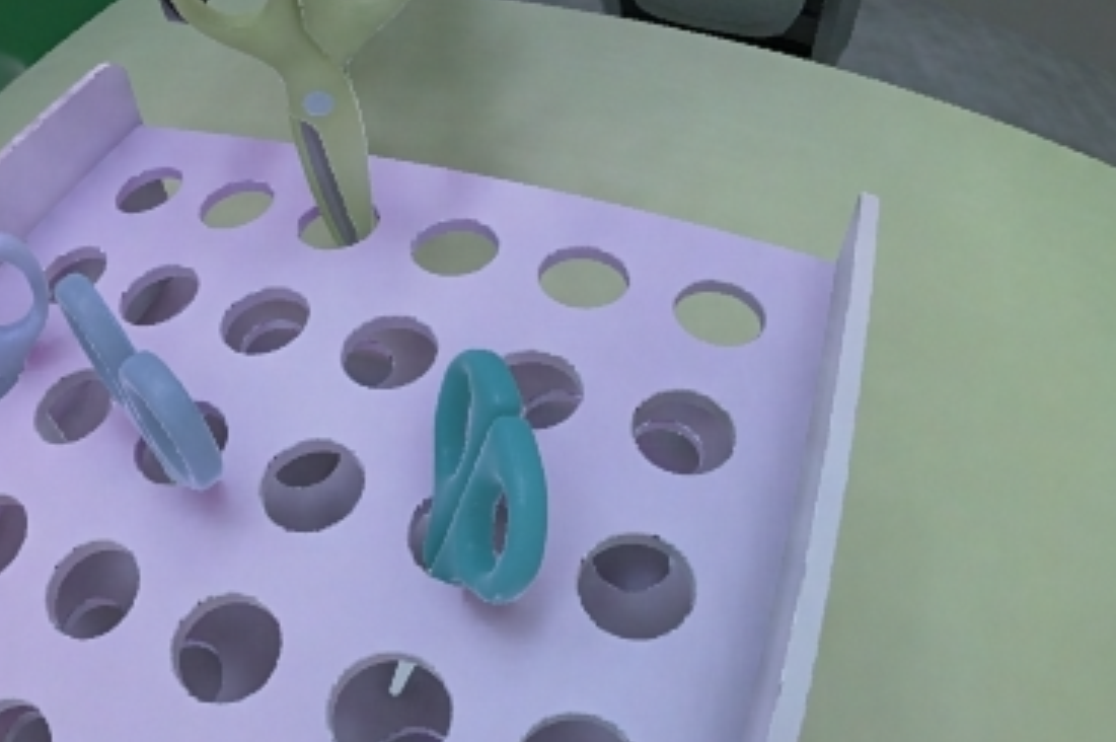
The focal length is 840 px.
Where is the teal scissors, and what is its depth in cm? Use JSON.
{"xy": [460, 524], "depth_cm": 17.1}
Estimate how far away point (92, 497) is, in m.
0.18
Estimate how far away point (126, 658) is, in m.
0.16
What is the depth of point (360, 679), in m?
0.24
